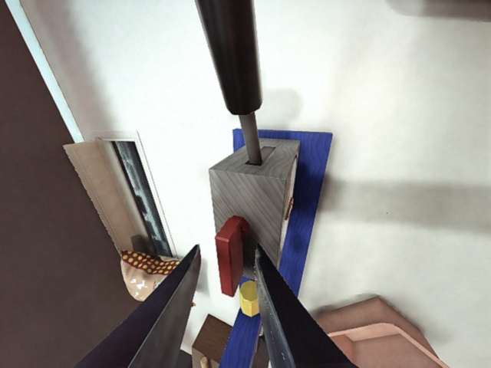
- Tell me how to nudge the arm so it's aiming right at the point at (382, 100).
- Right by 14.0 cm / up by 8.5 cm
- How long is a straight line from the fingertips to the point at (300, 198)?
- About 13.9 cm
- If you want to line up with the hatch cover located at (120, 197), is it a left or a right move?
- Left
